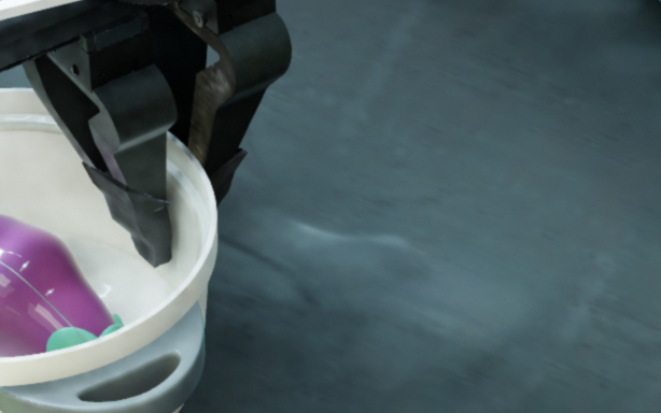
What's the length of the vector from the point at (356, 93) to the point at (515, 176) (metres)? Leave out the unit.
0.06
In this picture, how far from the camera is the point at (515, 176) (metres)? Leave out the unit.
1.30
For the log: distance between the point at (503, 67) and the point at (472, 336) (metres)? Leave out the unit.
0.12
